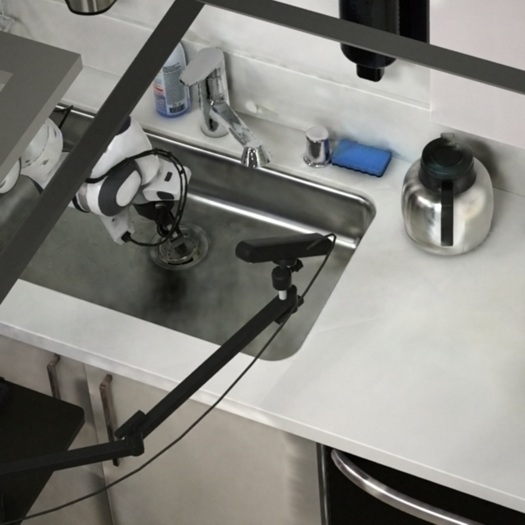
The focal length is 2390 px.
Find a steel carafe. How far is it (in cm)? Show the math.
Position in the image: (458, 229)
Opposite edges: (401, 205), (493, 205)
Size in pixels = 493 − 401 = 92 px
Physical size ≈ 16.3 cm
Distance from the camera = focal length × physical size ÷ size in pixels = 2390 × 16.3 ÷ 92 = 423.4 cm
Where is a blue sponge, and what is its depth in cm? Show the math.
Position in the image: (347, 157)
Opposite edges: (334, 151), (387, 165)
Size in pixels = √((387 − 334)² + (165 − 151)²) = 55 px
Physical size ≈ 10.3 cm
Distance from the camera = focal length × physical size ÷ size in pixels = 2390 × 10.3 ÷ 55 = 447.6 cm
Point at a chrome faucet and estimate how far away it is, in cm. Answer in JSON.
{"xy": [210, 117], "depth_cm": 443.0}
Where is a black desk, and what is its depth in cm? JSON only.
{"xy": [39, 454], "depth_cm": 399.1}
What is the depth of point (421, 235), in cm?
422.2
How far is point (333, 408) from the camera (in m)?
4.036
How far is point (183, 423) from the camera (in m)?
4.228
